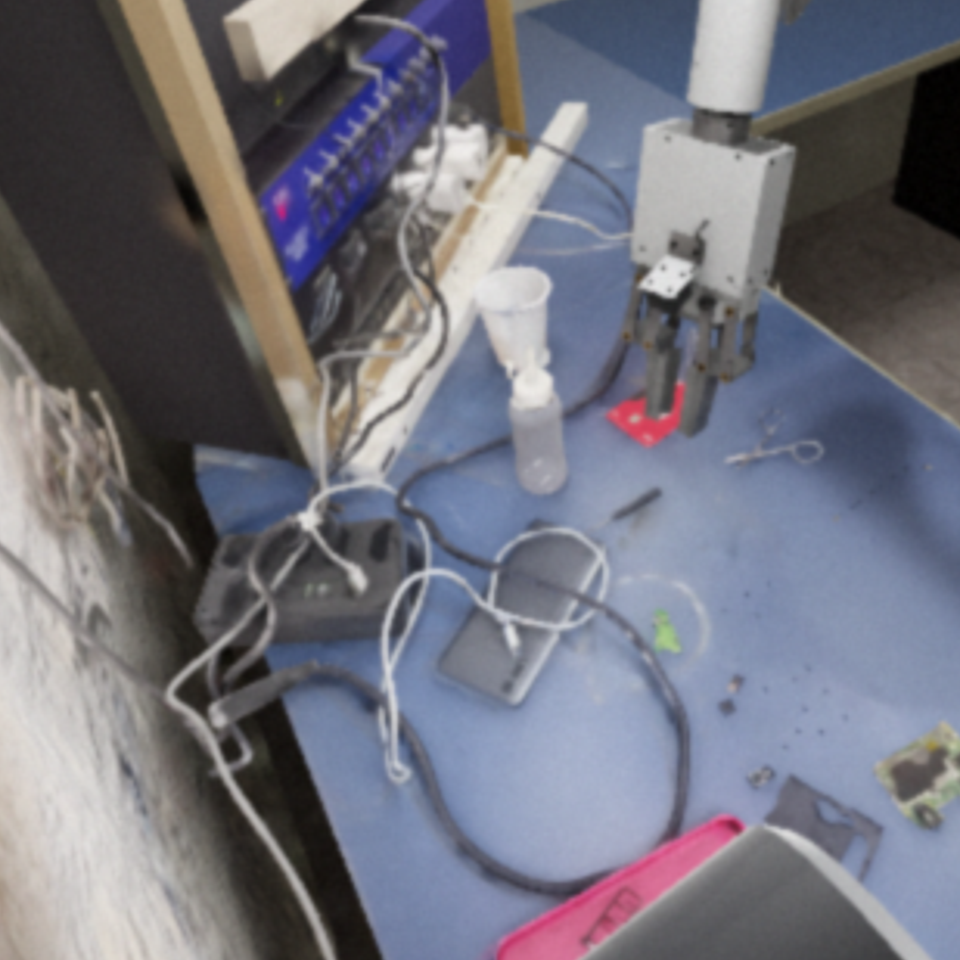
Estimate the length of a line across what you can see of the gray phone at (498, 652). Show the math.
Physical size ~ 7.5 cm
Opposite edges: (453, 630), (540, 673)
Size in the image = sqrt((540 - 453)**2 + (673 - 630)**2) = 97 px
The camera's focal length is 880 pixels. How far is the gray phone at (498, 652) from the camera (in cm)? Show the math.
Distance from the camera = focal length * physical size / size in the image = 880 * 7.5 / 97 = 68.0 cm
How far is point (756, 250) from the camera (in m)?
0.57
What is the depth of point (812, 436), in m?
0.79
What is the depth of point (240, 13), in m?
0.64
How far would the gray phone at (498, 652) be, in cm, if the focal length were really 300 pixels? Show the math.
Distance from the camera = focal length * physical size / size in the image = 300 * 7.5 / 97 = 23.2 cm
